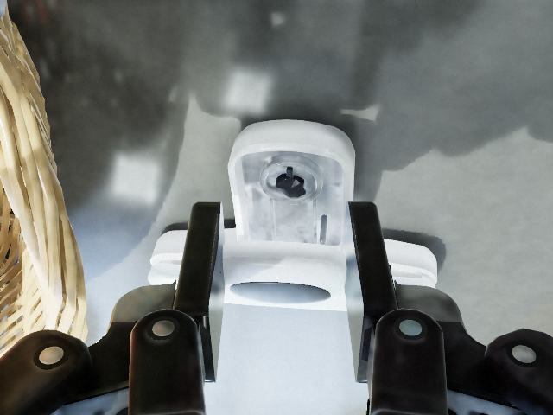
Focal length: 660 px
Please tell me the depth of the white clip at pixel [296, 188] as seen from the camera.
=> Its depth is about 17.1 centimeters.
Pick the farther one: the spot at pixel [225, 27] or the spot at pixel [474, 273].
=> The spot at pixel [474, 273].
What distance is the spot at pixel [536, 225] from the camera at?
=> The depth is 18.9 centimeters.
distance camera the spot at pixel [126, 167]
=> Maybe 19.0 centimeters.
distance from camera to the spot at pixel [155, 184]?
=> I'd estimate 19.4 centimeters.
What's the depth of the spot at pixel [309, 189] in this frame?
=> Depth: 17.5 centimeters.
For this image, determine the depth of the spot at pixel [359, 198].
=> Its depth is about 18.9 centimeters.
